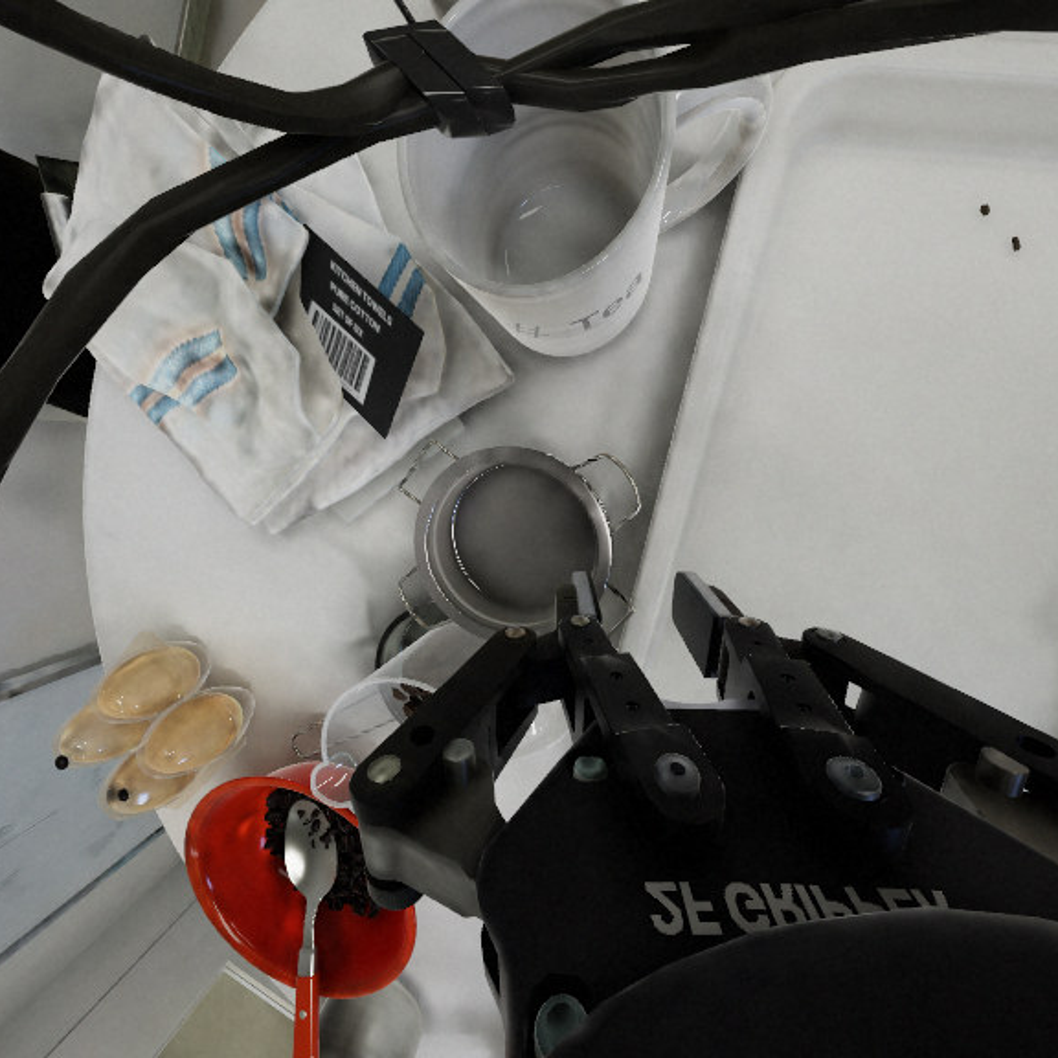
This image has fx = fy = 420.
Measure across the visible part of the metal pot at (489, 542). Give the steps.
True span ≈ 9.8 cm
Edge pixels: (413, 536), (613, 552)
Span in pixels = sqrt((613 - 413)^2 + (552 - 536)^2) = 201 px
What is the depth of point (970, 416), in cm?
18.5
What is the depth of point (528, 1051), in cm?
4.5
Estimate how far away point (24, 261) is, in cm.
36.1
